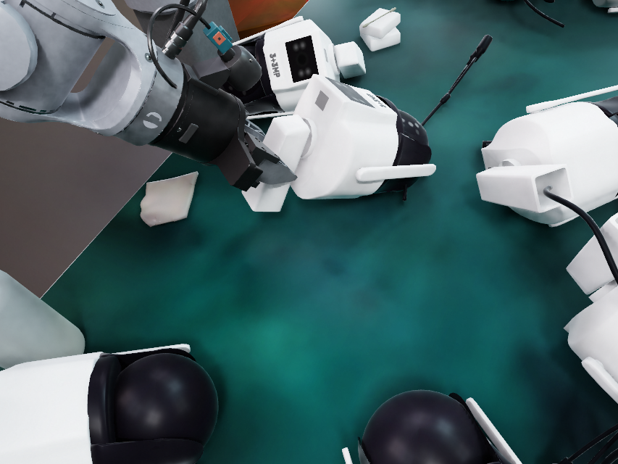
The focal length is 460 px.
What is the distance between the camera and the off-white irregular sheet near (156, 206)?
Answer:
~615 mm.
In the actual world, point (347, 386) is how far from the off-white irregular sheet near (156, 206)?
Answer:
~349 mm.
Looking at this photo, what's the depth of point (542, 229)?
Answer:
~501 mm.
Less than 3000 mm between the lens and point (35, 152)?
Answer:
Yes.
